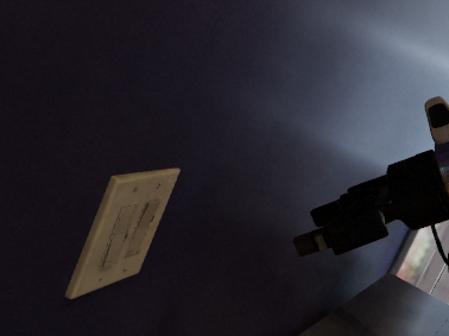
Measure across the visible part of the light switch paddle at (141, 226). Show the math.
Actual size ≈ 6.4 cm
Opposite edges: (128, 256), (154, 200)
Apparent size = √((154 − 128)² + (256 − 200)²) = 62 px
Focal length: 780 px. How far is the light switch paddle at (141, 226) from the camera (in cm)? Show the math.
Distance from the camera = focal length × actual size / apparent size = 780 × 6.4 / 62 = 80.5 cm
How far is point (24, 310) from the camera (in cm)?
66.6
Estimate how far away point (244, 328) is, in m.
1.346
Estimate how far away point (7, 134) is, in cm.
53.6
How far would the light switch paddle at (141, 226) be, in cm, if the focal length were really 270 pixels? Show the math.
Distance from the camera = focal length × actual size / apparent size = 270 × 6.4 / 62 = 27.9 cm
